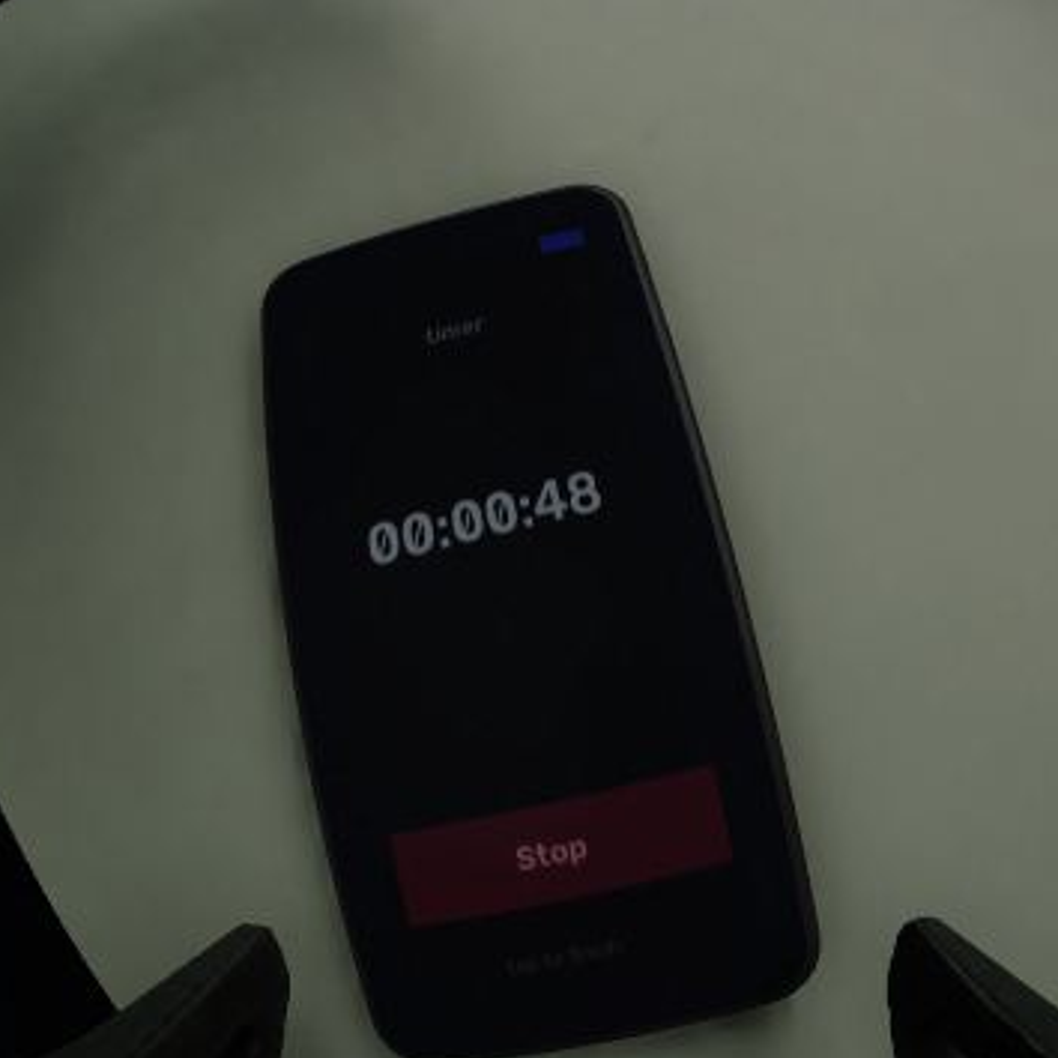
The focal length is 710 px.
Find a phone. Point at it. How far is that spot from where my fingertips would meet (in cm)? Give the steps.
Where the fingertips would meet: at (589, 969), depth ~ 9.1 cm
Phone: at (467, 401), depth ~ 13.0 cm
Forward = object depth - fingertip depth = 13.0 - 9.1 = 3.9 cm
Right of the fingertips ~ -2.3 cm
Down from the fingertips ~ -8.9 cm
Total distance = sqrt(forward**2 + right**2 + down**2) = sqrt(3.9**2 + (-2.3)**2 + (-8.9)**2) = 10.0 cm
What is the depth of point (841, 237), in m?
0.14
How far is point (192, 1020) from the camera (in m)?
0.06
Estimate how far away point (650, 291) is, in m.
0.13
